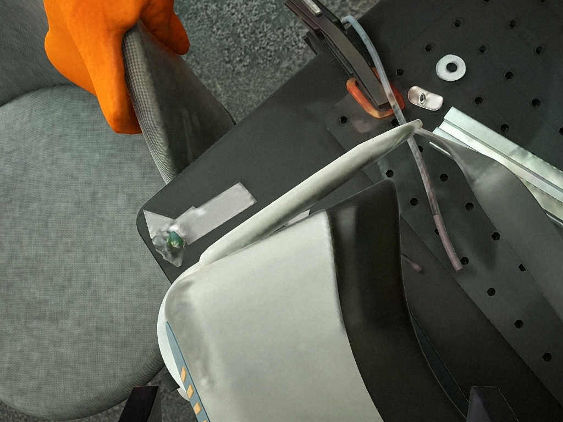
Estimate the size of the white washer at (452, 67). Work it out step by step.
True size ≈ 2.0 cm
Edges: (436, 65), (465, 70)
Size in pixels = √((465 - 436)² + (70 - 65)²) = 29 px
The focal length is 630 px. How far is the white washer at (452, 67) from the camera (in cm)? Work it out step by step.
Depth = focal length × true size / size in pixels = 630 × 2.0 / 29 = 43.4 cm
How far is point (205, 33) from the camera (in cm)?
136.4
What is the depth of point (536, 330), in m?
0.391
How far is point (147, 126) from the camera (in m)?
0.504
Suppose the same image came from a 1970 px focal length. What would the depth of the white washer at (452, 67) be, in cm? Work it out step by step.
Depth = focal length × true size / size in pixels = 1970 × 2.0 / 29 = 135.9 cm
